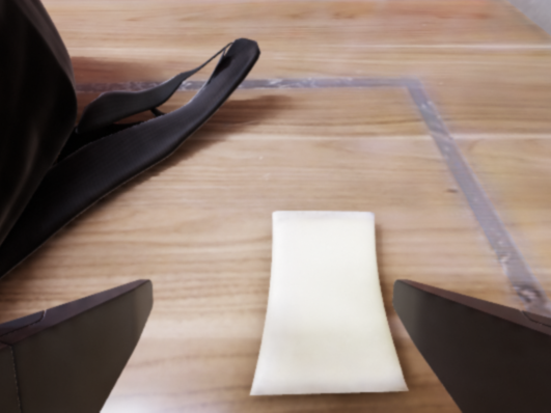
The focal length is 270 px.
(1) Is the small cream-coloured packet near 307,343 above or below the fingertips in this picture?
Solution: In the picture, the small cream-coloured packet near 307,343 is below the fingertips.
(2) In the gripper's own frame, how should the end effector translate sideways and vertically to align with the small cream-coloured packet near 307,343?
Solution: Shift 0.021 m to the right and 0.046 m down.
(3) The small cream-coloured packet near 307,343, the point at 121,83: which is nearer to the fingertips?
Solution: The small cream-coloured packet near 307,343 — that one's closer.
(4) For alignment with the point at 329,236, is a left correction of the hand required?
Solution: nope
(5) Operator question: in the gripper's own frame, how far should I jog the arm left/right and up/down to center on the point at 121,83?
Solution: Aligning the claw with the point at 121,83 in the gripper's own frame takes 0.162 m to the left and 0.143 m up.
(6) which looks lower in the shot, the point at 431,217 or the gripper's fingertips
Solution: The gripper's fingertips are lower in the shot.
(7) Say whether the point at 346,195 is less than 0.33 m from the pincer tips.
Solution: yep
